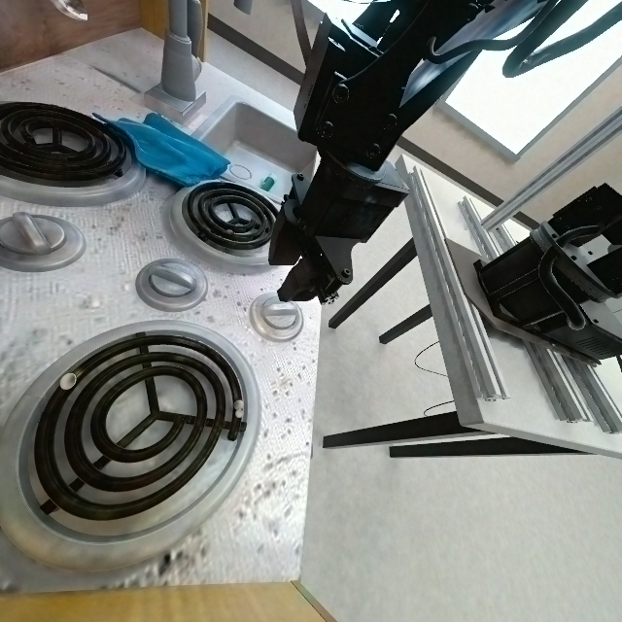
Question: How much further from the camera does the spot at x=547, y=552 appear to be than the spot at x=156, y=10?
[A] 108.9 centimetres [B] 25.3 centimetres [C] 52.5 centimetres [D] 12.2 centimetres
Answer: [C] 52.5 centimetres

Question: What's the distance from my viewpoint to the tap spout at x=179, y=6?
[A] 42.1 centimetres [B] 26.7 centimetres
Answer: [B] 26.7 centimetres

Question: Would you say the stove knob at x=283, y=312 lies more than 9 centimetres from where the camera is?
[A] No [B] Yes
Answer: [B] Yes

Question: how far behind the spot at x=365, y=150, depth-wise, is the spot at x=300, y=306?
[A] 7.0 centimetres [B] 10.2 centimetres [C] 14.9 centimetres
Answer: [C] 14.9 centimetres

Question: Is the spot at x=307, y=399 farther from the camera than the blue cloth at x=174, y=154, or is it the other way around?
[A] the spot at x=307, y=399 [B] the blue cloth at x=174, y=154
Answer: [B] the blue cloth at x=174, y=154

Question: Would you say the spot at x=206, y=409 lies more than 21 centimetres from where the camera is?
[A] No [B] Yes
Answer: [A] No

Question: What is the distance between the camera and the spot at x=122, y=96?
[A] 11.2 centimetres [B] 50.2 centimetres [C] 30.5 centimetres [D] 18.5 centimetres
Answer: [C] 30.5 centimetres

